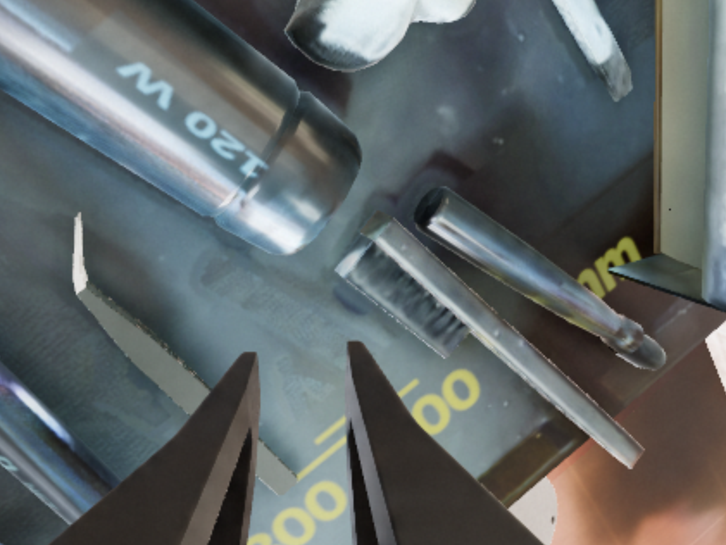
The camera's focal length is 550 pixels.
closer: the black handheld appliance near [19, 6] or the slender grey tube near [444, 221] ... the black handheld appliance
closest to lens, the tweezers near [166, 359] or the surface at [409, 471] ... the surface at [409, 471]
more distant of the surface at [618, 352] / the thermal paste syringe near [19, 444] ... the surface at [618, 352]
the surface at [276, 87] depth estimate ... 5.0 inches
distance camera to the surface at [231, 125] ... 4.7 inches
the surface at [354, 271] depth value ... 6.8 inches
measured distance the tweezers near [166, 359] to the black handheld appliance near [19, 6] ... 4.0 inches
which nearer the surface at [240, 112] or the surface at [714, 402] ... the surface at [240, 112]
